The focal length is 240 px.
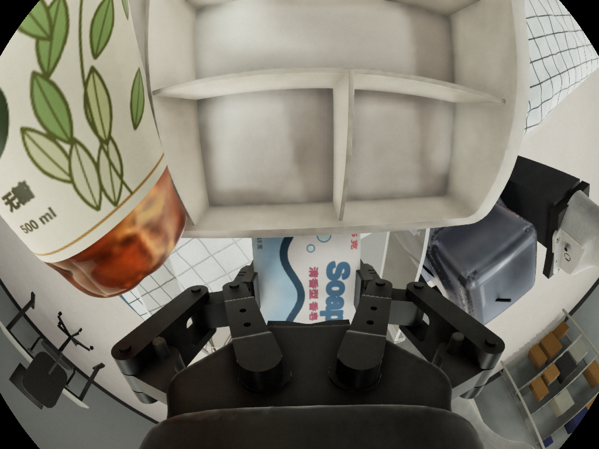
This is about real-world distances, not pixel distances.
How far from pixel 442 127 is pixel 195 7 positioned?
12.3 centimetres

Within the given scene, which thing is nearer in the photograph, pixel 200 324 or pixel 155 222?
pixel 155 222

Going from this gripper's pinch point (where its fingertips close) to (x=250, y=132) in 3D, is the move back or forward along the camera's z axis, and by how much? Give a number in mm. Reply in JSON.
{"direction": "back", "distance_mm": 58}

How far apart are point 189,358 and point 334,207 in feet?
0.300

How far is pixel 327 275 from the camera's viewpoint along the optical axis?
12.7 cm

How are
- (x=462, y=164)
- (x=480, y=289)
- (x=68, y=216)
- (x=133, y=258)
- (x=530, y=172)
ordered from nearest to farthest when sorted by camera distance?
1. (x=68, y=216)
2. (x=133, y=258)
3. (x=462, y=164)
4. (x=480, y=289)
5. (x=530, y=172)

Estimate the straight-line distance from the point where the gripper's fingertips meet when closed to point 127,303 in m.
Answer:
0.488

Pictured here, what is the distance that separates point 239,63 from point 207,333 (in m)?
0.121

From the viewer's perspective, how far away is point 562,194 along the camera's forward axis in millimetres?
285

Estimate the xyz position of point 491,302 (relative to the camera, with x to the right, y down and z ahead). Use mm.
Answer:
(398, 162, 358)

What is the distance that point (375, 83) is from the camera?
6.6 centimetres

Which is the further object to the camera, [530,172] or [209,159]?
[530,172]

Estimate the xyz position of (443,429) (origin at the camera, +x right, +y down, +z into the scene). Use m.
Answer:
(0.020, 0.028, 0.019)

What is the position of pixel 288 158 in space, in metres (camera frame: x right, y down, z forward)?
(-0.005, -0.028, 0.097)

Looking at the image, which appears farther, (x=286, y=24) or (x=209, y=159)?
(x=209, y=159)

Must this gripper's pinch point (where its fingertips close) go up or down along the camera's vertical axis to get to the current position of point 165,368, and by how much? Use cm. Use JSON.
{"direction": "down", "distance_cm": 1.7}

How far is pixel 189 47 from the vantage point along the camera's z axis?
7.0cm

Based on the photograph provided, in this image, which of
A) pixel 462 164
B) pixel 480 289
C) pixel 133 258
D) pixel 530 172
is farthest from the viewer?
pixel 530 172

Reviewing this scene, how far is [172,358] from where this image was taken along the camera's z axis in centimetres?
6.6

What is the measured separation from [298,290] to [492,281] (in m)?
0.424

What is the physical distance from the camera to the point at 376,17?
68 millimetres

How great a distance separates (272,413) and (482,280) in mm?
464

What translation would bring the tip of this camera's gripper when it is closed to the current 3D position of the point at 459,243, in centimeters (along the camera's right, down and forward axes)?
(32.8, 0.8, 26.3)

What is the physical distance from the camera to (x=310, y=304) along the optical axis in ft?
0.429

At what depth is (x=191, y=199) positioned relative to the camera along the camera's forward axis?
0.287ft

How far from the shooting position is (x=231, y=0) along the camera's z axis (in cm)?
6.5

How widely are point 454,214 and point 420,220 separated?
0.018m
